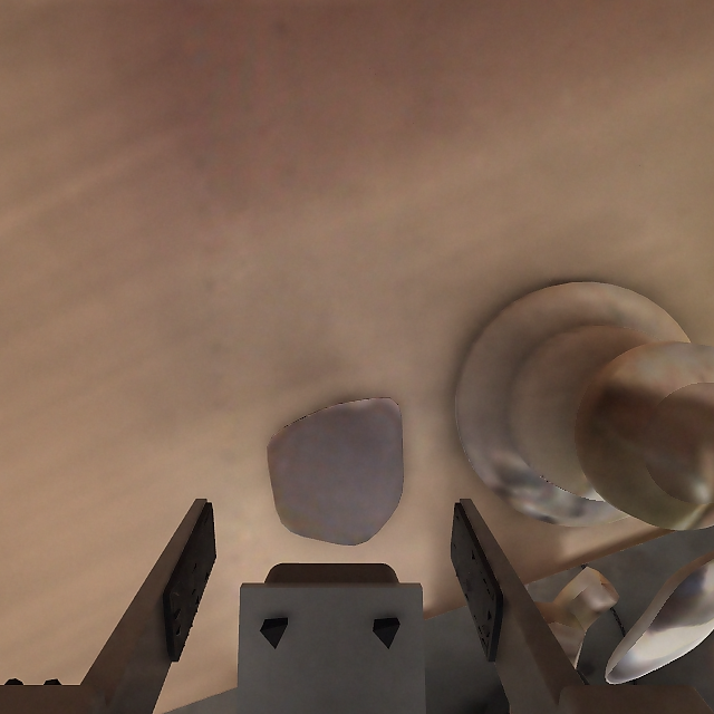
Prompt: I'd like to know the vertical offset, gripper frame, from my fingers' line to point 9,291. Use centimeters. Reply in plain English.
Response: Just 7.7 cm up.

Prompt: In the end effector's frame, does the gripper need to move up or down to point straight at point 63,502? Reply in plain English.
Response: Move the gripper down.

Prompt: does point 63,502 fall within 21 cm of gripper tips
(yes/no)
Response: yes

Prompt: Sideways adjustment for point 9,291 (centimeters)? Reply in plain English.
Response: Roughly 16.2 cm to the left.

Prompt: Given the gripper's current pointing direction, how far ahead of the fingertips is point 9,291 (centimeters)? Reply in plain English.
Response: 8.3 cm in the pointing direction.

